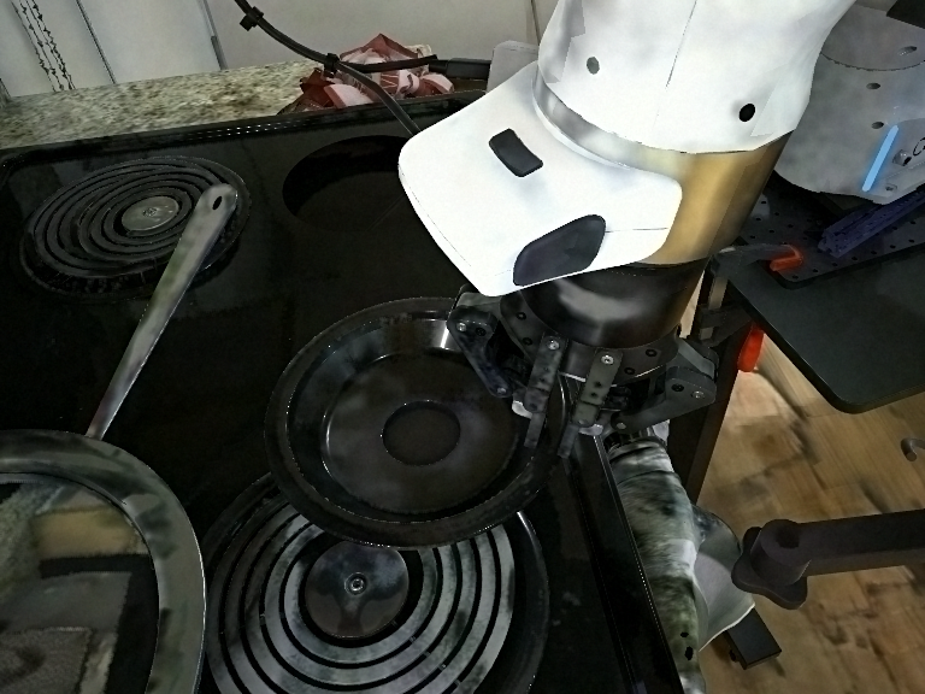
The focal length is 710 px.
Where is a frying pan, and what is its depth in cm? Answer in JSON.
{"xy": [198, 243], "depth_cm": 51.6}
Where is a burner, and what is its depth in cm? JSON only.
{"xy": [373, 594], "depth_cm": 42.4}
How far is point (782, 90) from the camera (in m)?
0.20
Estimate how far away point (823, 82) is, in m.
0.77
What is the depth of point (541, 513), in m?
0.47
